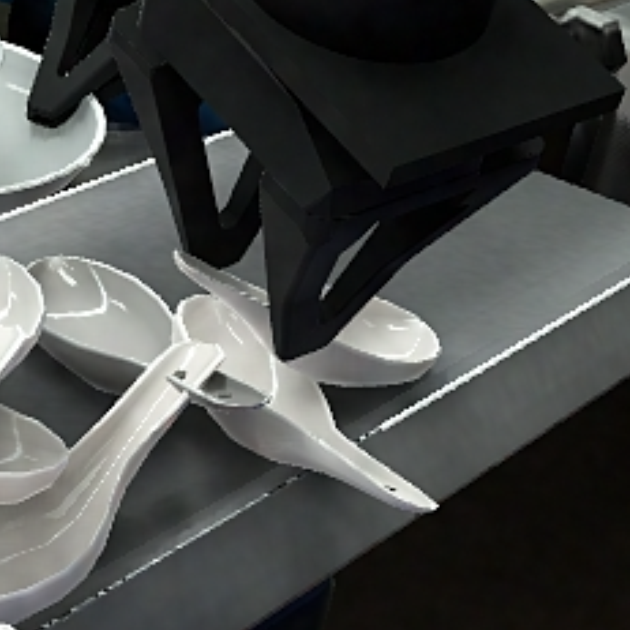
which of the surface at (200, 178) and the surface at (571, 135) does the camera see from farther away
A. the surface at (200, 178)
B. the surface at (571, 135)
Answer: B
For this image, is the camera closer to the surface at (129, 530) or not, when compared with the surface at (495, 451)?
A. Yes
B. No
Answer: A
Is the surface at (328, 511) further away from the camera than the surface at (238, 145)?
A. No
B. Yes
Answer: A
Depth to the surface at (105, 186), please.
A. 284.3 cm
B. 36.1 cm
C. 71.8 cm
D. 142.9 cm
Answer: C
